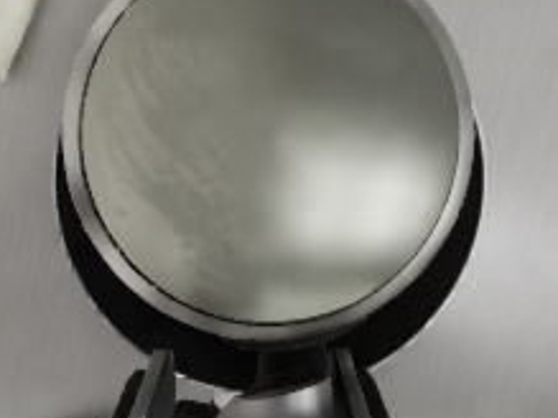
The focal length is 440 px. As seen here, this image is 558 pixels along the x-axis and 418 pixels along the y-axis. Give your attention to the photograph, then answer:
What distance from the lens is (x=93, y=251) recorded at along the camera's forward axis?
0.891 ft

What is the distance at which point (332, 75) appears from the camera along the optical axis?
0.366 ft

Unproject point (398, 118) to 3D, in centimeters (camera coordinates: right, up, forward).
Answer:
(3.0, 2.4, 11.5)

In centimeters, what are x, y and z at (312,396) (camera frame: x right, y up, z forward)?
(0.8, -5.3, 12.9)

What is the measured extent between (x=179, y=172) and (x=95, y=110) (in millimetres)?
28

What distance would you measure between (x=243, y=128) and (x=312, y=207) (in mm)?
27

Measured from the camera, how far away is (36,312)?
346mm

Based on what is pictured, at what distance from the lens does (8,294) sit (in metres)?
0.34

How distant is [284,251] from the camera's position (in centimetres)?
11.6

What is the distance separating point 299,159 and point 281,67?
24 mm

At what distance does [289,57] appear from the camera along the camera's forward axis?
0.362 feet

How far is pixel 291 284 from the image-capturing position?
0.12 m

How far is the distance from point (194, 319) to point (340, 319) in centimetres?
4.1

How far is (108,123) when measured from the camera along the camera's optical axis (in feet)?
0.37

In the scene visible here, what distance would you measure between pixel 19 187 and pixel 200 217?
292 millimetres

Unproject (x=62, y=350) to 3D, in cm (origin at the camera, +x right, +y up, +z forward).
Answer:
(-17.7, -11.3, 35.1)

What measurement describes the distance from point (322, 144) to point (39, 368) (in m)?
0.35

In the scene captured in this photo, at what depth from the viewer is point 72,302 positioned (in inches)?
13.69
